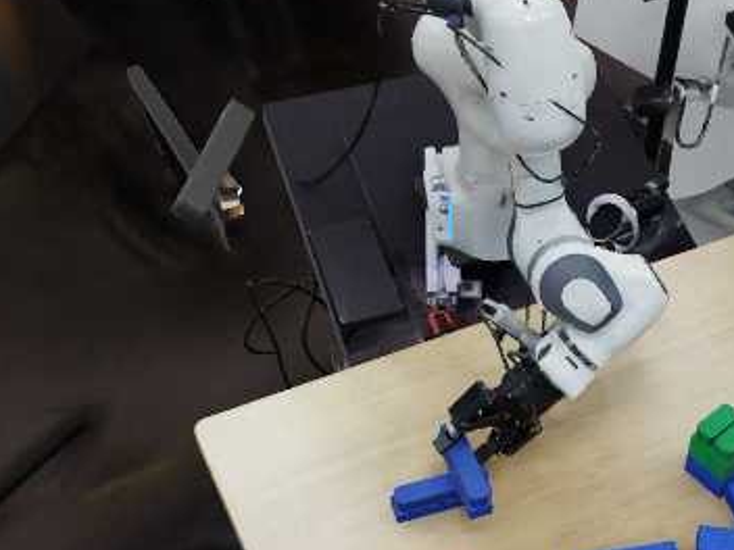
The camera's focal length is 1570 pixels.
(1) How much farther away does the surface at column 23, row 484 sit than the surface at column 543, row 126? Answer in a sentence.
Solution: The distance from the camera to the surface at column 23, row 484 exceeds that to the surface at column 543, row 126 by 126cm.
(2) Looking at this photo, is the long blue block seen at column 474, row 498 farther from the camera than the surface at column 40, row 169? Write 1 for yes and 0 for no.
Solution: 0
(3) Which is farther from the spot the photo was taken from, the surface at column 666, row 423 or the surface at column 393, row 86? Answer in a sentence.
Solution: For the surface at column 666, row 423 versus the surface at column 393, row 86, the deeper object is the surface at column 393, row 86.
